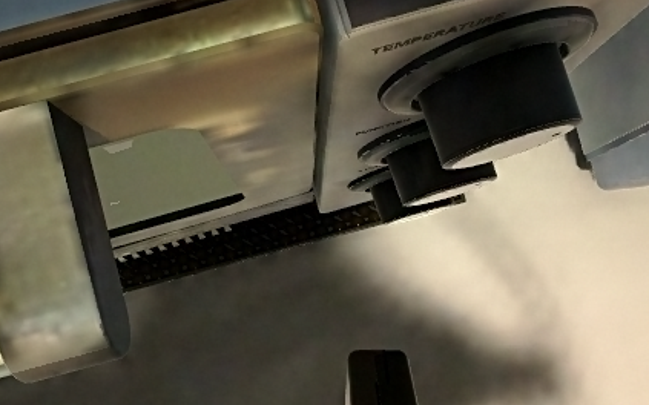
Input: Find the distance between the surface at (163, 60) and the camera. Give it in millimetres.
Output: 99 millimetres.
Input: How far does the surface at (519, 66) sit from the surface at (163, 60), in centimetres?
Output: 6.3 centimetres.
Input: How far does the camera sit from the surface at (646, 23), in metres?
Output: 0.249 metres.
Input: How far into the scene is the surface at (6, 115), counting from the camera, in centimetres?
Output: 9.8 centimetres.
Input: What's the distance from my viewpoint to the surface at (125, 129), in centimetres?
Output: 12.5 centimetres.
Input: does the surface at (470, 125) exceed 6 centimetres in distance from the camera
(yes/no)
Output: Yes.
